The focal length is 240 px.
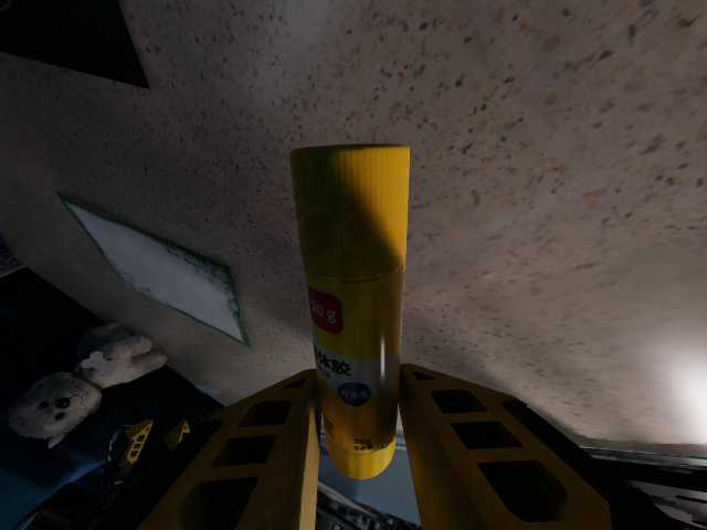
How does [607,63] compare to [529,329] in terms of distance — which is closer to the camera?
[607,63]

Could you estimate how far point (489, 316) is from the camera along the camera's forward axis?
16.2 cm

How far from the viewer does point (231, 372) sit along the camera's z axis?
489 millimetres

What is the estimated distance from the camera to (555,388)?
18.0 centimetres

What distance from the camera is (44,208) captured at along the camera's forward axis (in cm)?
33.4

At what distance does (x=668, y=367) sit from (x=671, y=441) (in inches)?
3.37

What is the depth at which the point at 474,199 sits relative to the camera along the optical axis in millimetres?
122

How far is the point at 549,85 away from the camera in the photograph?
8.9 cm

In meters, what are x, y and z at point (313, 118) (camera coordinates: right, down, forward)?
(-0.021, -0.078, 0.127)

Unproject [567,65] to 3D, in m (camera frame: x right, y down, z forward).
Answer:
(0.075, -0.070, 0.084)

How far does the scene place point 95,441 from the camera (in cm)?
61.0

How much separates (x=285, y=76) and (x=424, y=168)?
83 millimetres

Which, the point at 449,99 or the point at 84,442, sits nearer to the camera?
the point at 449,99

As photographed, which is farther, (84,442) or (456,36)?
(84,442)

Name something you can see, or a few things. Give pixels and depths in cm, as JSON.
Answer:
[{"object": "yellow cylinder", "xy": [341, 237], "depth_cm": 4.5}, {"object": "white sheet", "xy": [183, 284], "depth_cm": 31.2}, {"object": "yellow glue stick", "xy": [352, 361], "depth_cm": 5.7}]

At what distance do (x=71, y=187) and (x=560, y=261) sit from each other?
45.6cm

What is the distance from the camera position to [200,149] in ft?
0.552

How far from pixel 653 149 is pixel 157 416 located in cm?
103.5
